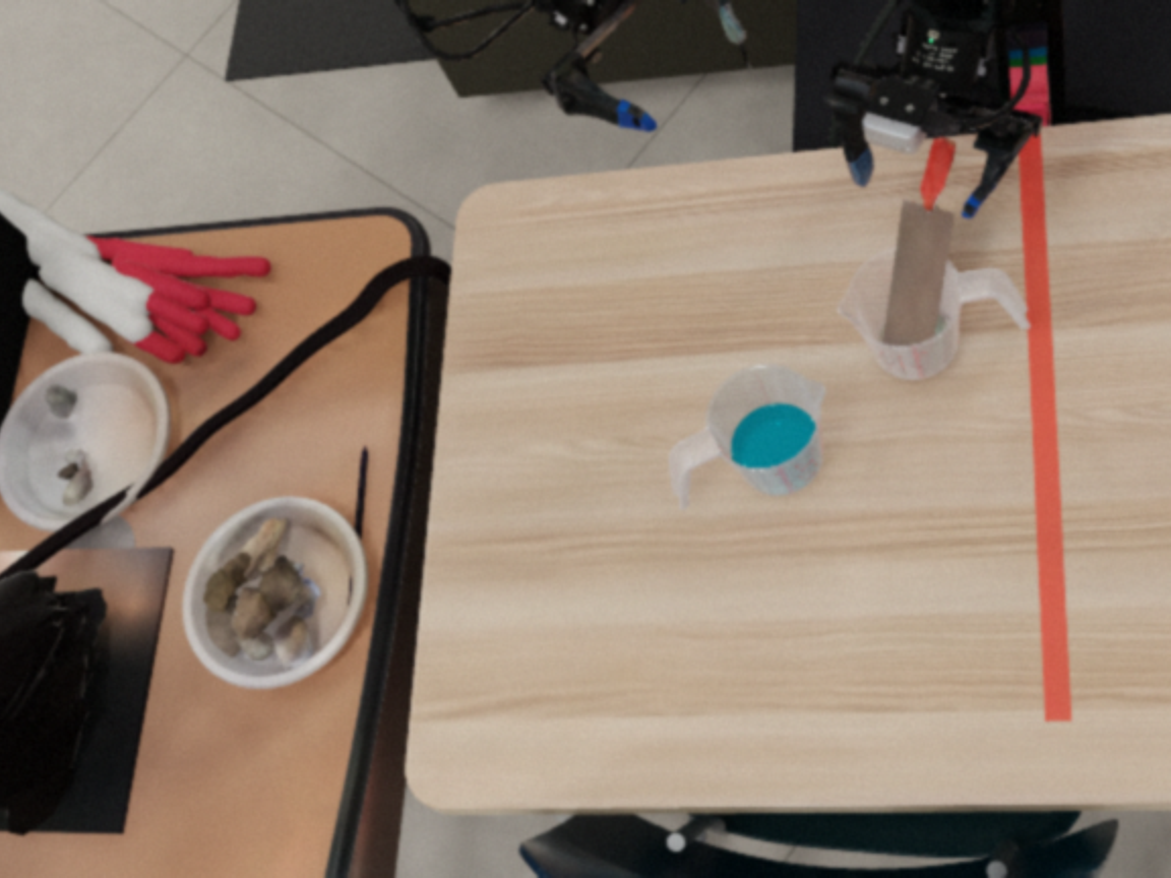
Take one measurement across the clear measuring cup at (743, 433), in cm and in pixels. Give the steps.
Actual size ≈ 11.8 cm
Endpoints: (677, 443), (821, 423)
Apparent size = √((821 - 677)² + (443 - 423)²) = 145 px
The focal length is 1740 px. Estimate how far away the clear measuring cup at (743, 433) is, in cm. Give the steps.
Distance from the camera = focal length × actual size / apparent size = 1740 × 11.8 / 145 = 141.6 cm
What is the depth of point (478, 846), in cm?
220.2
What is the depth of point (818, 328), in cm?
152.1
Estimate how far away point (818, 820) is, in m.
1.642
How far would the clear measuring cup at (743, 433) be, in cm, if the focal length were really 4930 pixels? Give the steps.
Distance from the camera = focal length × actual size / apparent size = 4930 × 11.8 / 145 = 401.2 cm
